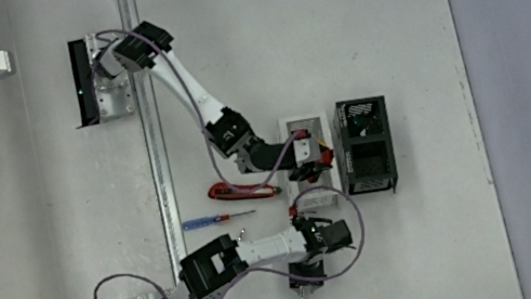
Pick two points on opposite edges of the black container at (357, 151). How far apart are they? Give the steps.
Actual span ≈ 12.1 cm
Edges: (339, 152), (392, 143)
Span in the image = √((392 - 339)² + (152 - 143)²) = 54 px
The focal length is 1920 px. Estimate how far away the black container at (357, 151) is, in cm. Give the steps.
Distance = focal length · actual span / span in the image = 1920 · 12.1 / 54 = 430.2 cm
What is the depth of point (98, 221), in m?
4.252
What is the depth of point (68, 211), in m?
4.255
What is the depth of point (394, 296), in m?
4.238
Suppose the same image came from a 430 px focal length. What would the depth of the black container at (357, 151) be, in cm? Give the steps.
Distance = focal length · actual span / span in the image = 430 · 12.1 / 54 = 96.4 cm
